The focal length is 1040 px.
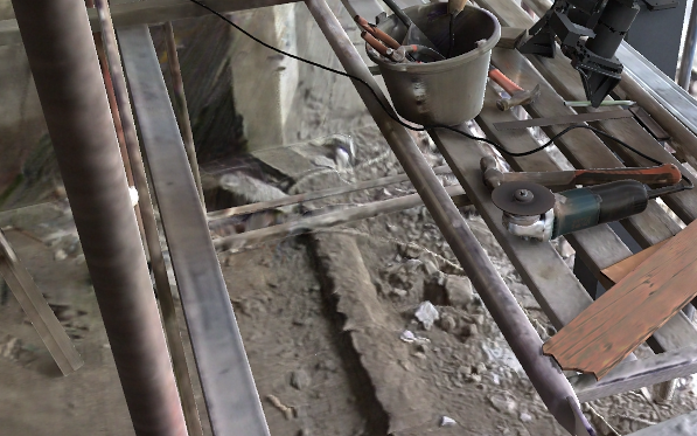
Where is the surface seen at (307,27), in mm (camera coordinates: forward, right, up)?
(3412, -134, 622)

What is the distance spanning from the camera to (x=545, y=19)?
2.084 meters

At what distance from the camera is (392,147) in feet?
6.243

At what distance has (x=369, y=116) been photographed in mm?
3674

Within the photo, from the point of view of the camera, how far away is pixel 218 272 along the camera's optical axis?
1746 mm

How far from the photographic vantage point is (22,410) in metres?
2.659

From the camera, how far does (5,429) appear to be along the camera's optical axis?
2.608 meters

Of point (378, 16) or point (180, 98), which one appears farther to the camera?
point (180, 98)

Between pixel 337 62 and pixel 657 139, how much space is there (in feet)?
5.833

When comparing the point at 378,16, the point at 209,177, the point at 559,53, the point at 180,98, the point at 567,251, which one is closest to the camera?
the point at 378,16

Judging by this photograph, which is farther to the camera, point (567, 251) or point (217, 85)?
point (217, 85)

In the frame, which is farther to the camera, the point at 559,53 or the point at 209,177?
the point at 209,177

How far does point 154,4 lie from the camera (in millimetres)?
2505

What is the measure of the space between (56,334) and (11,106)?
0.876m

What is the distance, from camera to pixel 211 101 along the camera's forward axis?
3.444m

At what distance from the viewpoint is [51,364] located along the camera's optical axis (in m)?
2.799

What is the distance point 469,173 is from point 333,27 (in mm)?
636

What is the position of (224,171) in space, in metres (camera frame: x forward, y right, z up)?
(3.397, -0.403, 0.152)

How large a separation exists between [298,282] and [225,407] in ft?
5.036

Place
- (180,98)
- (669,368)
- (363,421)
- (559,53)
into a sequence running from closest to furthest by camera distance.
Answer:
(669,368) < (559,53) < (363,421) < (180,98)

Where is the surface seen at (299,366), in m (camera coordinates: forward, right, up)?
(2.731, -0.129, -0.390)

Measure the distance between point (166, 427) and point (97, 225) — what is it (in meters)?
0.221

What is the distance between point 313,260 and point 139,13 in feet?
3.064
